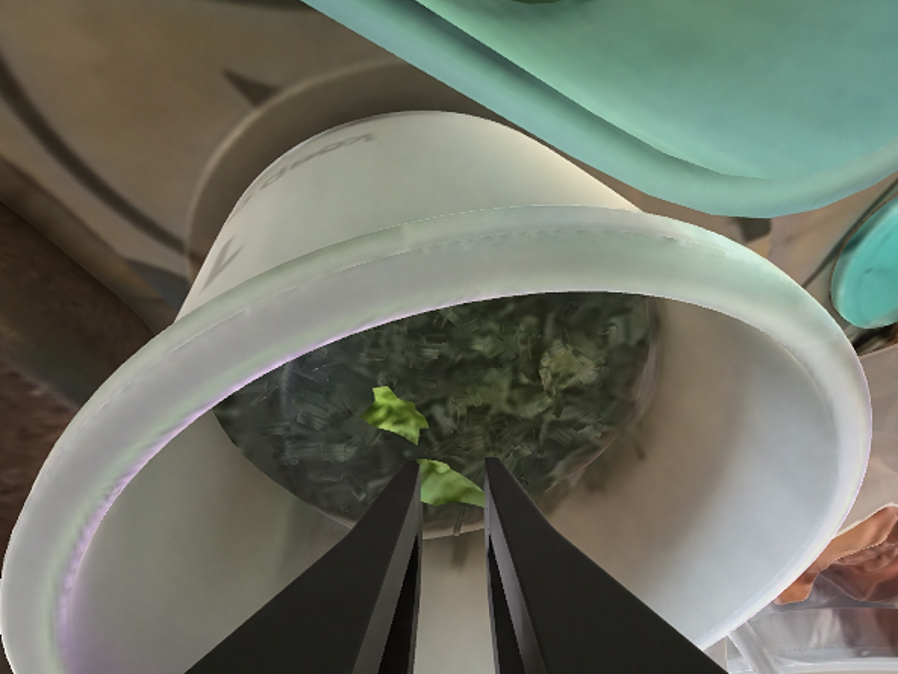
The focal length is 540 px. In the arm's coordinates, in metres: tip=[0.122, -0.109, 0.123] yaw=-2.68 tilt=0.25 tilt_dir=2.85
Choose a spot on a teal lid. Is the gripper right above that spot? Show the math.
Teal lid: pixel (885, 280)
Where the gripper would land: (423, 353)
Error right in the picture ≈ 0.191 m
Error up in the picture ≈ -0.016 m (measured in the arm's xy plane; from this camera angle, the point appears above the landing spot)
Picture right, in the arm's axes = (cos(yaw), sin(yaw)) = (cos(-2.68), sin(-2.68)) = (-0.895, -0.445)
Picture up, in the arm's axes = (-sin(yaw), cos(yaw)) = (0.445, -0.895)
Move = error right × picture right + error up × picture up = 0.191 × (-0.895, -0.445) + (-0.016) × (0.445, -0.895) = (-0.178, -0.071) m
New position = tip + move = (0.122, -0.109) + (-0.178, -0.071) = (-0.056, -0.180) m
Distance to move = √((-0.178)² + (-0.071)²) = 0.192 m
Lined up (within 0.02 m)? 0.192 ≥ 0.02, so no
